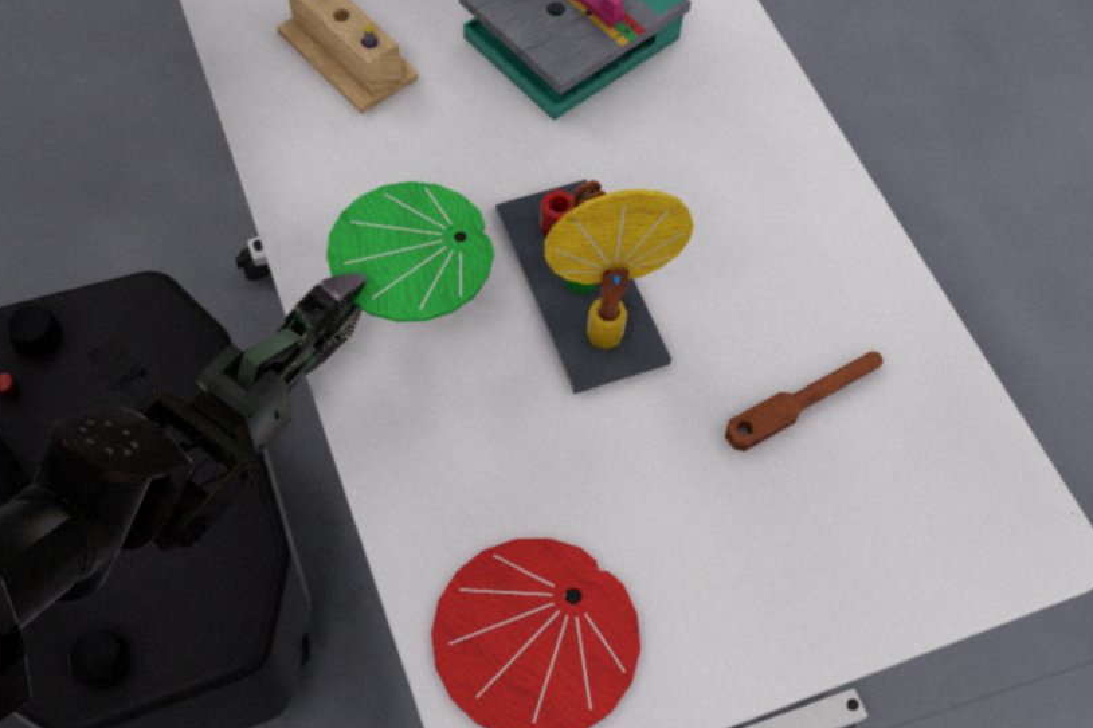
closer one (the green disc at x=408, y=226, the bit block) - The green disc.
